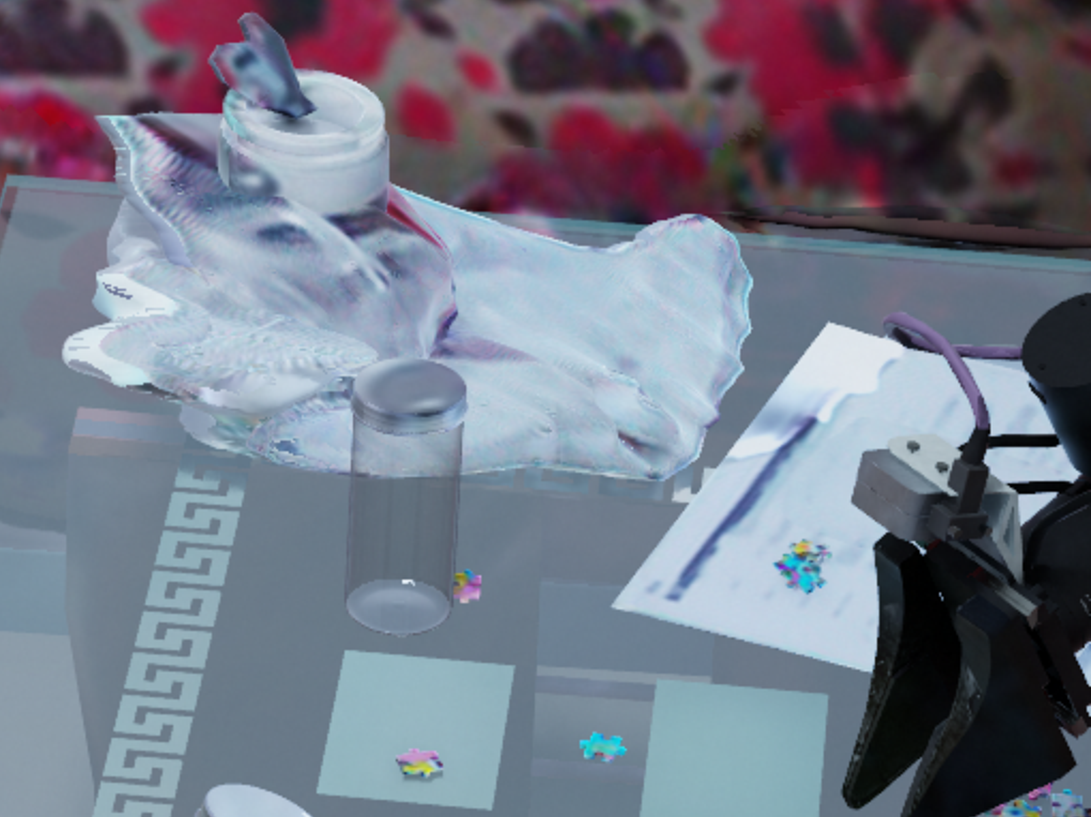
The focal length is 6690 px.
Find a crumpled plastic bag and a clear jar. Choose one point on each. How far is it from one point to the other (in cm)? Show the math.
Crumpled plastic bag: pixel (362, 270), depth ≈ 320.7 cm
Clear jar: pixel (405, 582), depth ≈ 309.8 cm
Difference in the image plane ≈ 14.9 cm
Depth difference = 320.7 − 309.8 = 10.9 cm
Total distance = √(difference in the image plane² + depth difference²) = √(14.9² + 10.9²) = 18.5 cm
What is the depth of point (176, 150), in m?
3.290
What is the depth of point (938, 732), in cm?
284.4
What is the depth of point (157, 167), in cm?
328.9
